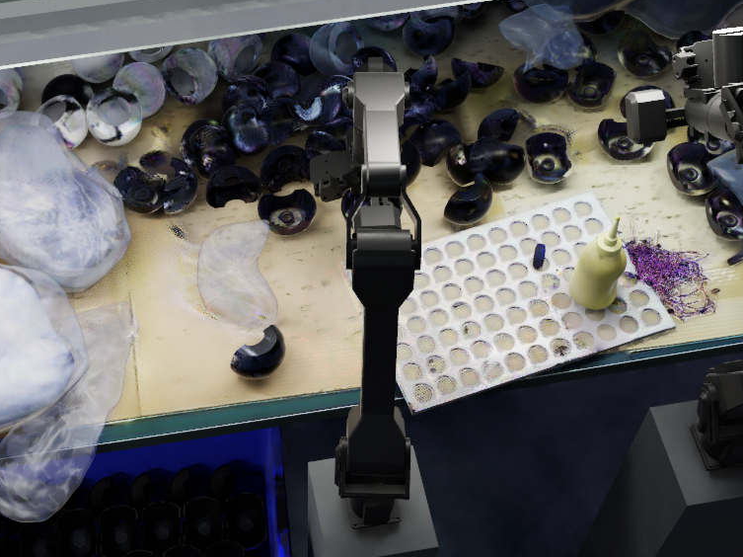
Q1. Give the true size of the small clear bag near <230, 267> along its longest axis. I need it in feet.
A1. 0.5 feet.

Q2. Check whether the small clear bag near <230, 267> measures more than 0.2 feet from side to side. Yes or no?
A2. Yes.

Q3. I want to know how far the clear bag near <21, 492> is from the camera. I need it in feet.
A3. 5.1 feet.

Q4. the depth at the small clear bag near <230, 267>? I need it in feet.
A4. 5.7 feet.

